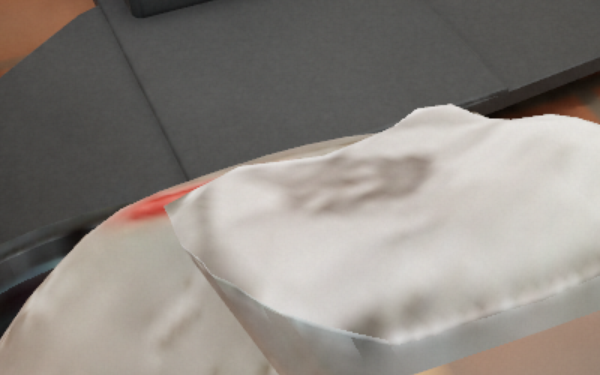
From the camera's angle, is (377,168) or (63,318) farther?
(63,318)

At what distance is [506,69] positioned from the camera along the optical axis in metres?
0.71

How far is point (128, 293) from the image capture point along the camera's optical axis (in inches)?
7.98

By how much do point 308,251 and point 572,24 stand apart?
677 mm

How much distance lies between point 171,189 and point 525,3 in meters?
0.62

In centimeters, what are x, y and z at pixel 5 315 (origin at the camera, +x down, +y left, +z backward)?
(4.7, 10.8, -33.4)

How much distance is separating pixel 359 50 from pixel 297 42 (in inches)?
2.06

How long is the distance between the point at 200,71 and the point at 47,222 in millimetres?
183

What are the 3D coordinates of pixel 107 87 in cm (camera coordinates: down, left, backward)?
(-7.9, 15.1, -71.5)

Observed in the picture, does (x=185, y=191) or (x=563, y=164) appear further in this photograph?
(x=185, y=191)

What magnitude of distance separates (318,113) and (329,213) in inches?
21.34

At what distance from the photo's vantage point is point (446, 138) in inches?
5.79

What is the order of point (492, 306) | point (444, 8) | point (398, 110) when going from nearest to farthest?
point (492, 306) < point (398, 110) < point (444, 8)

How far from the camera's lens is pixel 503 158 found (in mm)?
134

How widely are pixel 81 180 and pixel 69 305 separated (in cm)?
44.5

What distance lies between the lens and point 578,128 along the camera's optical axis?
13.6 centimetres

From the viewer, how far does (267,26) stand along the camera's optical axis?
76.1 cm

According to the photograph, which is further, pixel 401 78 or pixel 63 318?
pixel 401 78

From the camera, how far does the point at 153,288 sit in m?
0.20

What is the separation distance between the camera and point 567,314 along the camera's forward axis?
121 millimetres

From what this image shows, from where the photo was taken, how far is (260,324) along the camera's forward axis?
0.14 metres

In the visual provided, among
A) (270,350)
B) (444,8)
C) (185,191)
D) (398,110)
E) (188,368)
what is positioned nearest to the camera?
(270,350)

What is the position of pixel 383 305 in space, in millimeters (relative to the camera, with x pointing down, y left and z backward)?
(16, -11, -121)
